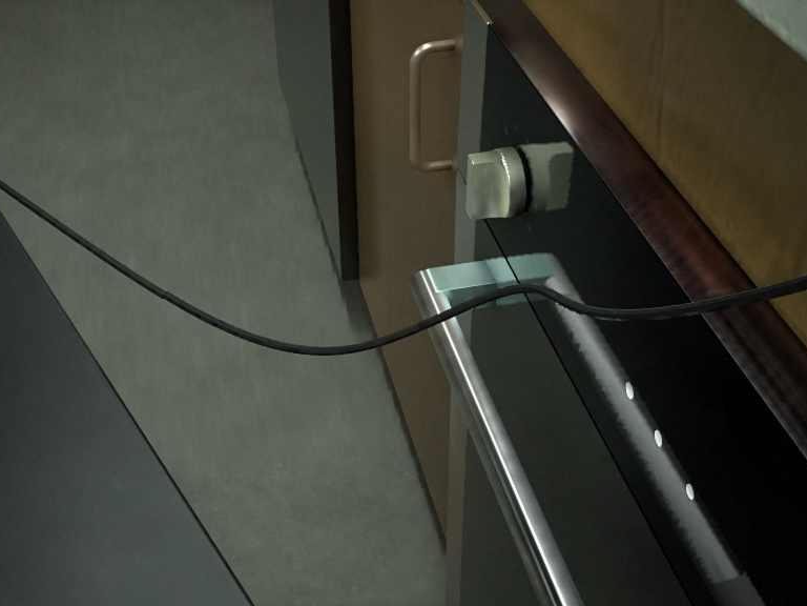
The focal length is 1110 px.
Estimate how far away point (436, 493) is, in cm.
114.1
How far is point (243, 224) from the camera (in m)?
1.801
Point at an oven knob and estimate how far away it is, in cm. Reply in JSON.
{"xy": [489, 189], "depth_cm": 59.6}
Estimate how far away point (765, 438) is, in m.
0.375
